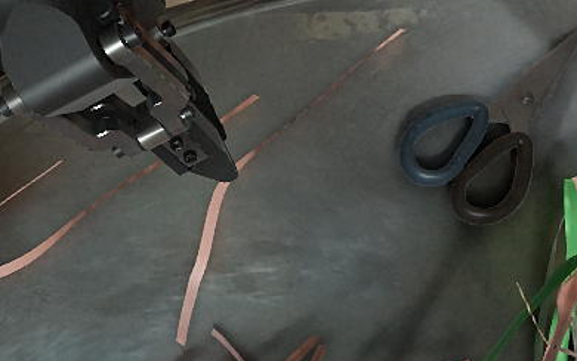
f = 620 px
Which is more close to camera, the scissors at (543, 82) or the spot at (96, 114)?
A. the spot at (96, 114) B. the scissors at (543, 82)
A
Which is more close to camera, the spot at (196, 8) or the spot at (249, 360)?
A. the spot at (196, 8) B. the spot at (249, 360)
B
Which is more close to camera, the spot at (265, 206) or the spot at (170, 65)?
A. the spot at (265, 206) B. the spot at (170, 65)
B
What depth would a depth sensor at the camera report for the spot at (246, 133)?
A. 0.283 m B. 0.587 m C. 0.407 m
C
What's the camera depth reading for the spot at (98, 159)?
A. 0.693 m B. 0.220 m C. 0.390 m
C
Quick check: how far is the spot at (170, 65) from the scissors at (543, 82)?
A. 2.656 m B. 0.326 m C. 0.656 m D. 1.320 m
B
How much distance lies between the spot at (196, 8) and the spot at (98, 159), point to point?
A. 0.270 m B. 0.139 m
B
